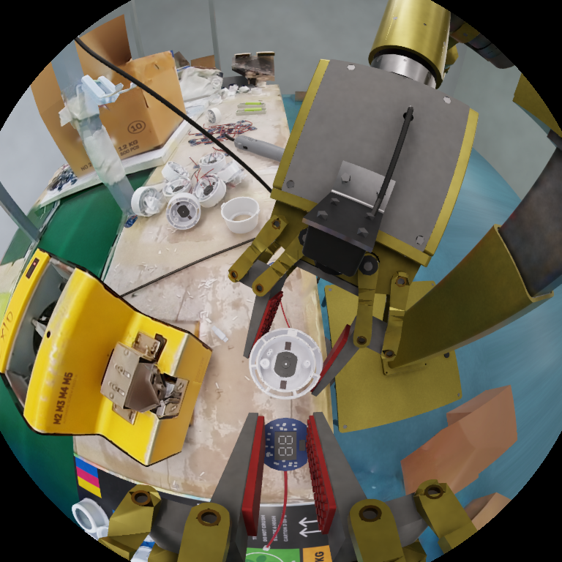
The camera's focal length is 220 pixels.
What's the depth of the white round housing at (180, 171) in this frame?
14.7 in.

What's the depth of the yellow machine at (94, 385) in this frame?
4.3 in.

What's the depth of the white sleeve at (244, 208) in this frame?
12.6 in.

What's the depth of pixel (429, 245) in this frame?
3.5 in.

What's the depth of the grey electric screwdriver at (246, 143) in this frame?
16.0 in.

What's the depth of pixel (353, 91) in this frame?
3.1 in.

